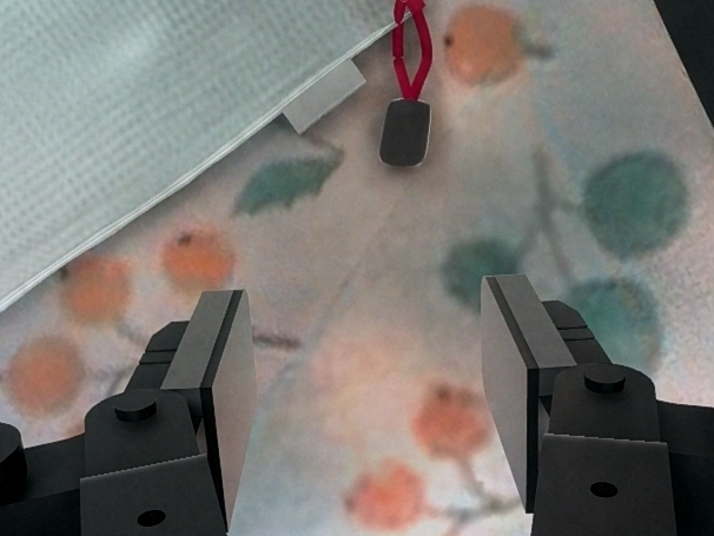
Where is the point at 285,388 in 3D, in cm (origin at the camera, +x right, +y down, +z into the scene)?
(-2.0, 3.3, 26.5)

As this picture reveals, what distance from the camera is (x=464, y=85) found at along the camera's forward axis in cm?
26.5

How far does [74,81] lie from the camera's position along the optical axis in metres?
0.260

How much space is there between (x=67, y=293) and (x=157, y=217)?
0.106 feet

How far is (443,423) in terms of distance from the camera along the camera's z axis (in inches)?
10.45

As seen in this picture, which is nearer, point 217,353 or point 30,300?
point 217,353

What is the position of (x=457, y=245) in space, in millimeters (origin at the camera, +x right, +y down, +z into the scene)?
(28, -6, 265)

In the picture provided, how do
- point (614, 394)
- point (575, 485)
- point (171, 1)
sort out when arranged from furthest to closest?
point (171, 1)
point (614, 394)
point (575, 485)

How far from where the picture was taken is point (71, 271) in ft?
0.864

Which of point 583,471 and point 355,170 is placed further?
point 355,170

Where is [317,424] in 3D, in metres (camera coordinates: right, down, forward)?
(-0.011, 0.044, 0.265)

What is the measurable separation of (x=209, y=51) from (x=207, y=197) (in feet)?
0.132

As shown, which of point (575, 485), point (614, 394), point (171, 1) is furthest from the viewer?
point (171, 1)

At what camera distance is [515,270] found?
266mm

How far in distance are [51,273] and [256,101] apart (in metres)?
0.072

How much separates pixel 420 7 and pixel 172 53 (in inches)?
2.71

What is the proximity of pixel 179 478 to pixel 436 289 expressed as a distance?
17.9cm

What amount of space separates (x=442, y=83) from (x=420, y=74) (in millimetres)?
12

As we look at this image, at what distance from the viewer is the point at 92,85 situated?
0.259 metres

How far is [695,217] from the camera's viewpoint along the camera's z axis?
0.267 m

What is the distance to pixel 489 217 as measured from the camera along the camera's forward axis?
0.265m

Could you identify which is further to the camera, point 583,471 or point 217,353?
point 217,353

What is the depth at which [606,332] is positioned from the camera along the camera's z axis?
266 millimetres
